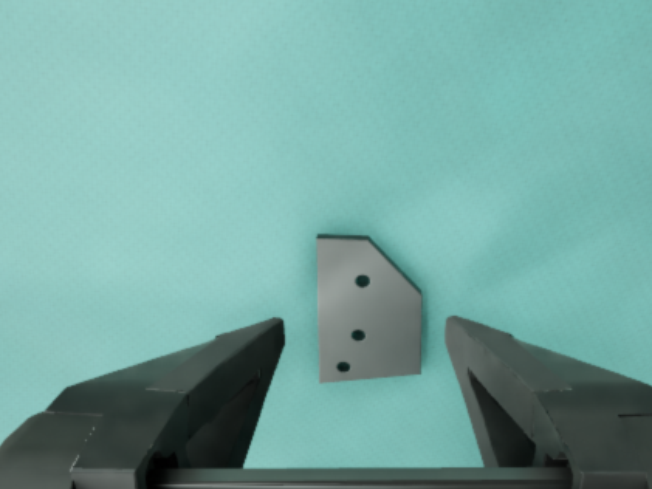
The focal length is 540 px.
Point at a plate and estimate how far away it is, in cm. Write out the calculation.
Position in the image: (391, 296)
Edges: (317, 308), (422, 306)
Span in the image = √((422 - 317)² + (308 - 306)²) = 105 px
True span ≈ 3.7 cm
Distance = focal length × true span / span in the image = 540 × 3.7 / 105 = 19.0 cm
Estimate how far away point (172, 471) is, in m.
0.102
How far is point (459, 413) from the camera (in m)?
0.220
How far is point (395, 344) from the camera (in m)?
0.199
